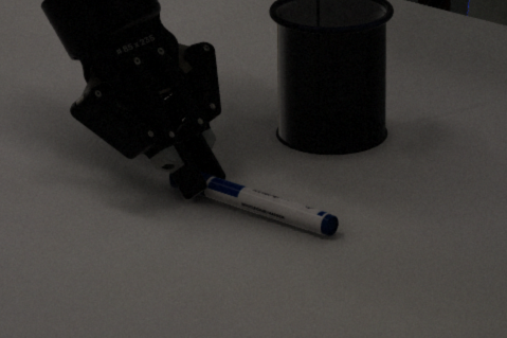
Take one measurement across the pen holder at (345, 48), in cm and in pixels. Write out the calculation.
True size ~ 8.0 cm
Edge pixels: (277, 71), (386, 71)
Apparent size = 386 - 277 = 109 px
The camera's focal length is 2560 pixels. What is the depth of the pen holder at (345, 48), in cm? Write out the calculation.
Depth = focal length * true size / apparent size = 2560 * 8.0 / 109 = 187.9 cm
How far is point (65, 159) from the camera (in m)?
1.890
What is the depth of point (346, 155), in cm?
188.2
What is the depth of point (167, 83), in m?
1.822
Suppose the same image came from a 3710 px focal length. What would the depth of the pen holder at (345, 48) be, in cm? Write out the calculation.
Depth = focal length * true size / apparent size = 3710 * 8.0 / 109 = 272.3 cm
